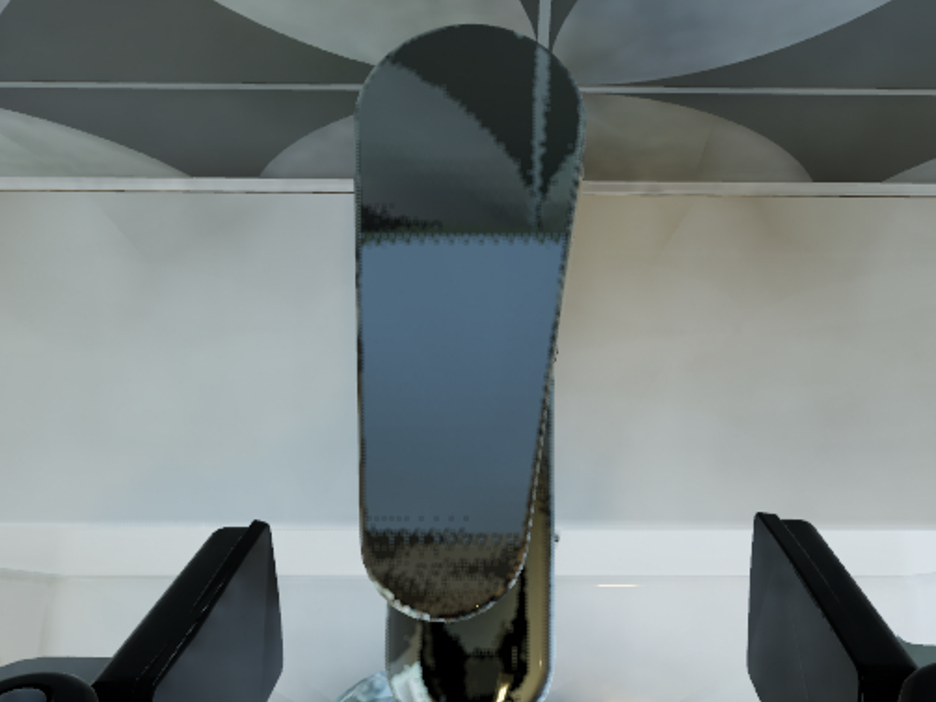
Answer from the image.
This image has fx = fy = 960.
How far does the camera sit from the chrome tap handle (centimeters)? Leave out the unit.
Answer:
17.9
Check whether the chrome tap handle measures more than 1.5 centimeters from side to side. (yes/no)
Answer:
yes
